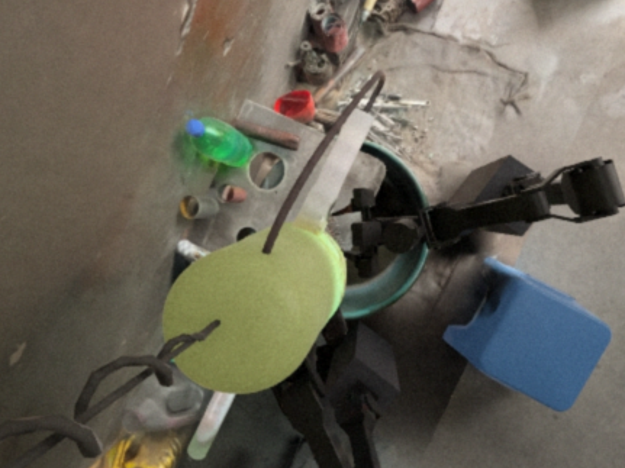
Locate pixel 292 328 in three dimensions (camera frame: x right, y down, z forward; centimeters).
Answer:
(-1.3, 6.3, 27.1)

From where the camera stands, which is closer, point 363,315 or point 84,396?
point 84,396

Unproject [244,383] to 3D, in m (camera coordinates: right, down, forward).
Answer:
(-0.046, 0.100, 0.275)

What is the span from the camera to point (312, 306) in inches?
11.57

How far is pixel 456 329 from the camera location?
124.8cm

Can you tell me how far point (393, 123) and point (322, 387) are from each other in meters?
0.92

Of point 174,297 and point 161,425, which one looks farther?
point 161,425

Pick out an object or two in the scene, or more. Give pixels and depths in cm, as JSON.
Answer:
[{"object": "brown rod", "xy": [279, 136], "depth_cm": 97.5}, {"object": "blue stool", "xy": [560, 352], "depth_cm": 101.5}, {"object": "hanging drill", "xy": [228, 339], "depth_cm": 26.9}]

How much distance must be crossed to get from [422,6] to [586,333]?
106.2 cm

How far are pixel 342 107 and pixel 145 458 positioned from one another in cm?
121.8

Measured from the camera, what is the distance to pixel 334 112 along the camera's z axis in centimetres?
130.4

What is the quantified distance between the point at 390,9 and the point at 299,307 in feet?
4.11

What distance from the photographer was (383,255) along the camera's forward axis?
1210mm

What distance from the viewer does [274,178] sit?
1.12m

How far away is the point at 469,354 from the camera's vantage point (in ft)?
3.65

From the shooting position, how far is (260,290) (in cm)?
26.8

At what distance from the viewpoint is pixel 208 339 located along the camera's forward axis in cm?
27.2

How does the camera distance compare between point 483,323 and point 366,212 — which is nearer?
point 366,212
